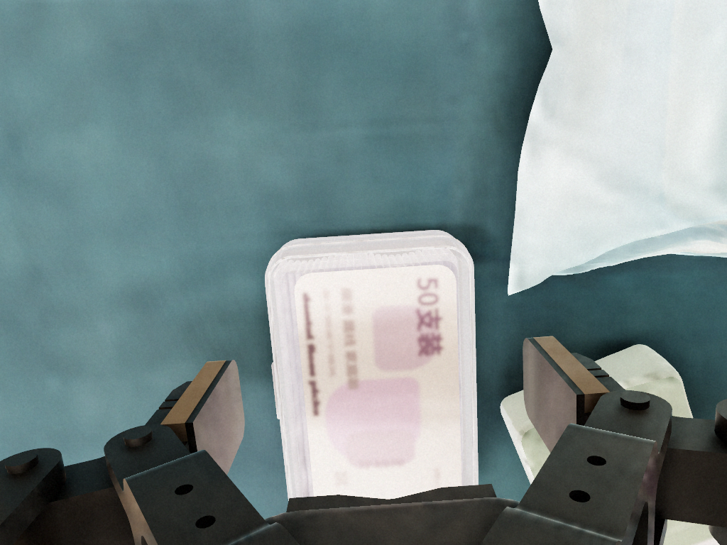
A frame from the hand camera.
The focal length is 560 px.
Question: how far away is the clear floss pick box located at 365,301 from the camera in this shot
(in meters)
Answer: Its depth is about 0.151m.

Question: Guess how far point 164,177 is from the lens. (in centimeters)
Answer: Around 16.8cm.

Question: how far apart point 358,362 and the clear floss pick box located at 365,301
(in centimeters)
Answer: Estimated: 1.8cm.

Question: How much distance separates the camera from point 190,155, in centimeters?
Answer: Its depth is about 16.7cm.

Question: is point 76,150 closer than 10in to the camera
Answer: Yes.

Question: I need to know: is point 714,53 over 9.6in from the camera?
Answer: No.

